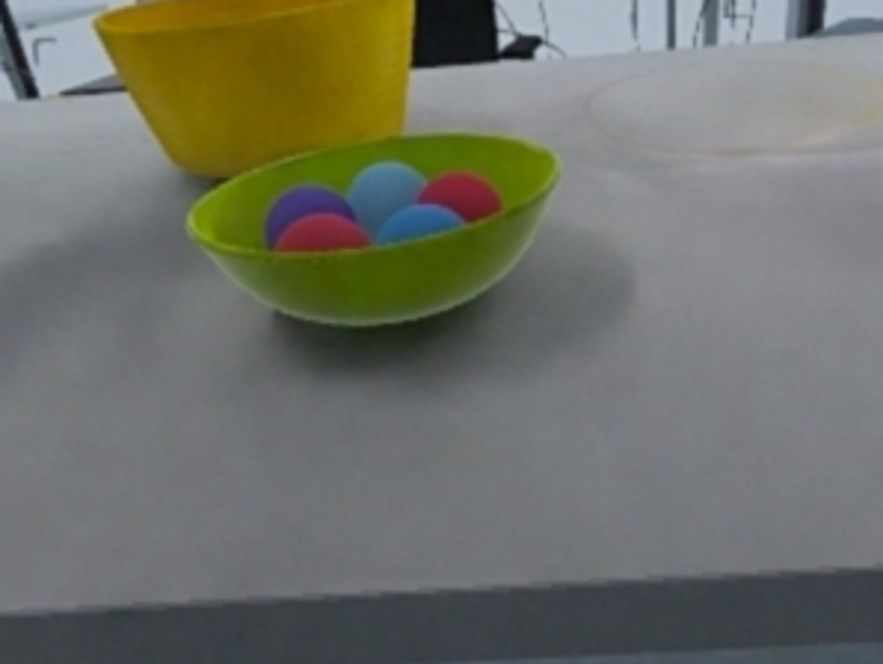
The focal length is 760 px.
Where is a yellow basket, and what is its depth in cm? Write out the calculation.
Pixel: (194, 96)
Edge pixels: (130, 95), (411, 60)
Span in the image = √((411 - 130)² + (95 - 60)²) = 283 px
True span ≈ 17.5 cm
Depth = focal length · true span / span in the image = 760 · 17.5 / 283 = 47.0 cm
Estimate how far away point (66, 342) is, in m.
0.311
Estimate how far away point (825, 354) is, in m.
0.260
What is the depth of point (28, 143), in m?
0.641
